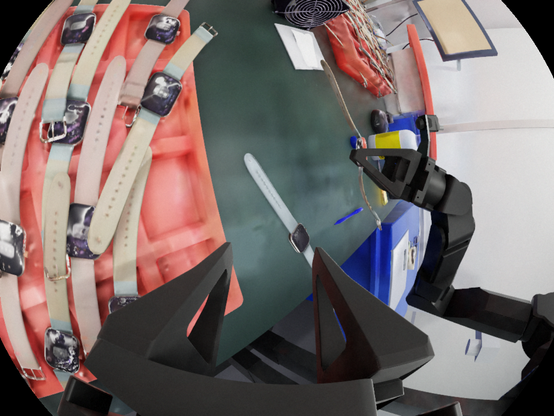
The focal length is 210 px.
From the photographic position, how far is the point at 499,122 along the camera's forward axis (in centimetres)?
64.1

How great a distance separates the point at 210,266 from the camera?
7.9 cm

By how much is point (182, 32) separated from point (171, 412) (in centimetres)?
28.0

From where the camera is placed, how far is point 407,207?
2.903 feet

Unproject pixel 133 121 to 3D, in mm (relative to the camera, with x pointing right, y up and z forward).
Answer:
(-121, 73, 140)

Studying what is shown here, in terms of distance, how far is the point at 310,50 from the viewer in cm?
36.5

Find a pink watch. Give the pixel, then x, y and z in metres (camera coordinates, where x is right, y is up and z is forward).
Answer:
[166, 24], at (-0.115, 0.192, 0.139)

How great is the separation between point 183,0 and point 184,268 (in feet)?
1.04

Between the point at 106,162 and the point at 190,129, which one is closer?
the point at 106,162

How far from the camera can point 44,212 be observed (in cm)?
8.3

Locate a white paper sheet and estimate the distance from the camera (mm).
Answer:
(299, 59), 340 mm

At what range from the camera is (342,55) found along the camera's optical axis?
0.44 meters

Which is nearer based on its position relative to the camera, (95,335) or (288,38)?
(95,335)

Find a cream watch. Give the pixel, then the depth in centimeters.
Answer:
[125, 173], 12.5 centimeters

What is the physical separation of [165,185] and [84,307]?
0.424ft

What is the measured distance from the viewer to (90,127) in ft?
0.34

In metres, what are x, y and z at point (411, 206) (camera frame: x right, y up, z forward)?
(0.686, 0.010, 0.921)

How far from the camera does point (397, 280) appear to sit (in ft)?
2.23

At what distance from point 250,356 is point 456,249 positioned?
0.54 m

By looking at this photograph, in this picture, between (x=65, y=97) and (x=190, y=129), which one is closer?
(x=65, y=97)
